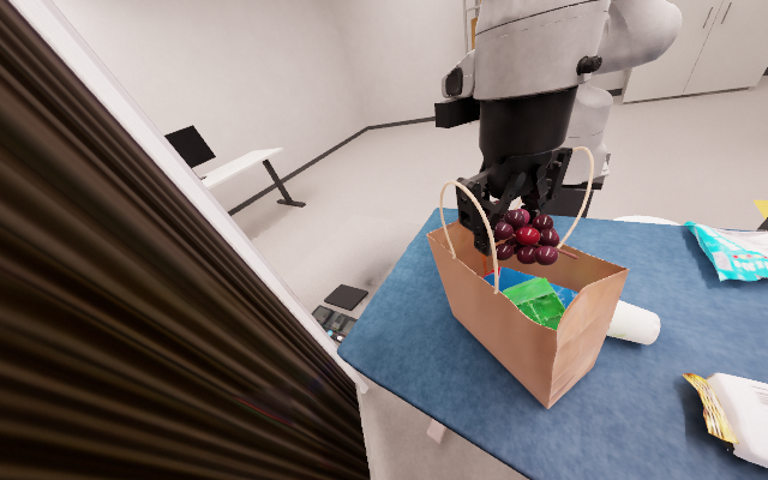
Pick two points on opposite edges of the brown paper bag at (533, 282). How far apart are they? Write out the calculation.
Actual size ≈ 26.9 cm
Edge pixels: (451, 310), (604, 260)
Apparent size = √((604 − 451)² + (310 − 260)²) = 161 px
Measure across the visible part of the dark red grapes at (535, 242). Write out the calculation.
Actual size ≈ 5.4 cm
Edge pixels: (534, 262), (537, 216)
Apparent size = √((537 − 534)² + (262 − 216)²) = 46 px
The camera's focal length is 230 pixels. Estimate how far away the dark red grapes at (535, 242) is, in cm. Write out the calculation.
Distance from the camera = focal length × actual size / apparent size = 230 × 5.4 / 46 = 27.0 cm
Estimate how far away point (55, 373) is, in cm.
21.0
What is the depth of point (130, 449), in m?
0.239
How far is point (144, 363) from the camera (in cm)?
28.1
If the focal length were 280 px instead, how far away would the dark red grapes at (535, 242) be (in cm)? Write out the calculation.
Distance from the camera = focal length × actual size / apparent size = 280 × 5.4 / 46 = 32.9 cm
